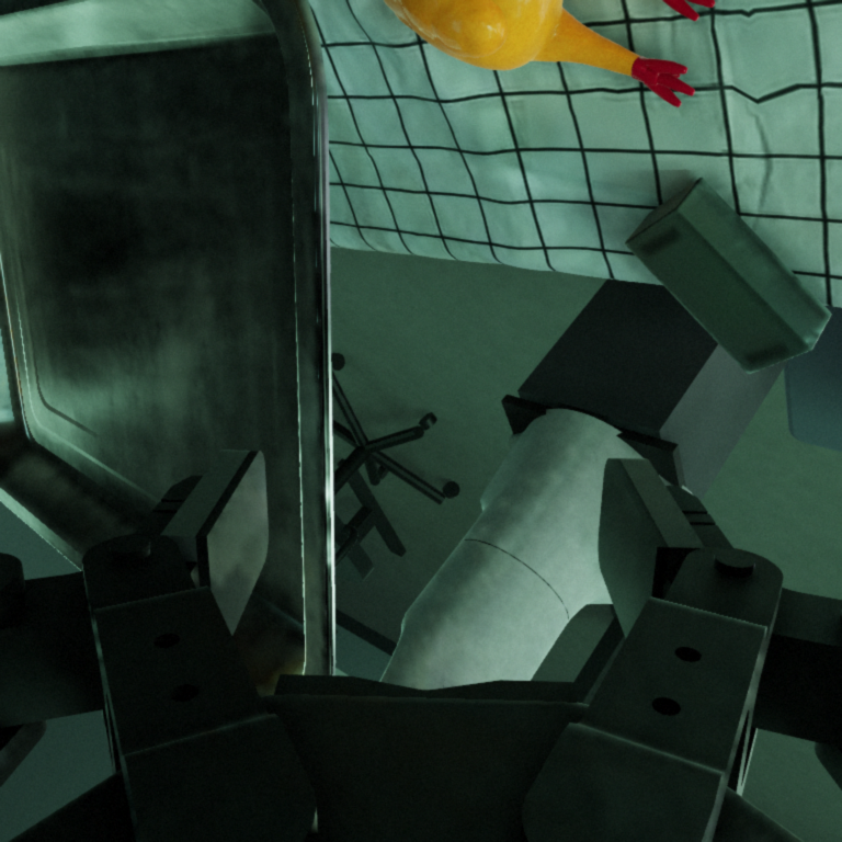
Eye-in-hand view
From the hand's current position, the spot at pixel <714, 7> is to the right.
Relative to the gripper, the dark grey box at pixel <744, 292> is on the right.
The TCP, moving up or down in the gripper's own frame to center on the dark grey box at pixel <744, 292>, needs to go 20 millimetres down.
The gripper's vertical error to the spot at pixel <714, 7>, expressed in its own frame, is 121 millimetres up.
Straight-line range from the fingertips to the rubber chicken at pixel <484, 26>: 331 millimetres.
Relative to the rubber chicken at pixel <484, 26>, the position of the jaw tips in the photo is lower.
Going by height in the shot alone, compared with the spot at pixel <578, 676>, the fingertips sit higher.
